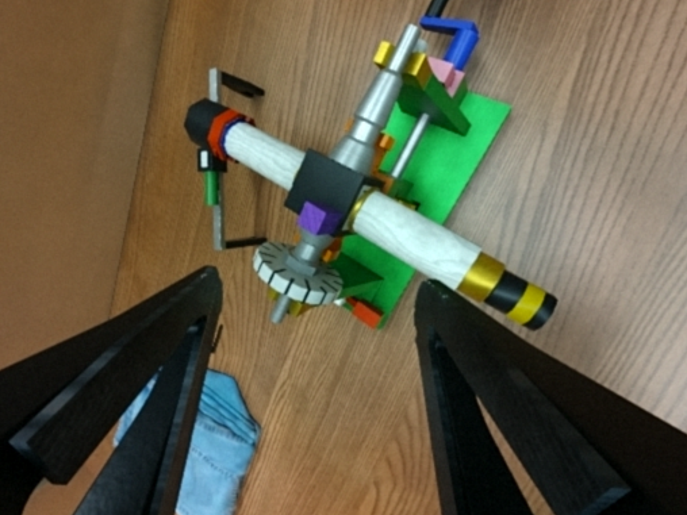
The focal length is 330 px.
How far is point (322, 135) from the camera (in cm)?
39.6
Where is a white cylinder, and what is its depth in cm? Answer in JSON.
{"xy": [396, 230], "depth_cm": 18.1}
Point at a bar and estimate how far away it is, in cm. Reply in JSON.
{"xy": [208, 169], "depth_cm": 35.4}
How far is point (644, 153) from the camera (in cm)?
26.3
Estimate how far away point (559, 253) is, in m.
0.293
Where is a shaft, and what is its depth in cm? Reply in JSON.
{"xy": [318, 176], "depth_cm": 19.6}
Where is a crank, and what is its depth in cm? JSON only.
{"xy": [457, 54], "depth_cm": 26.6}
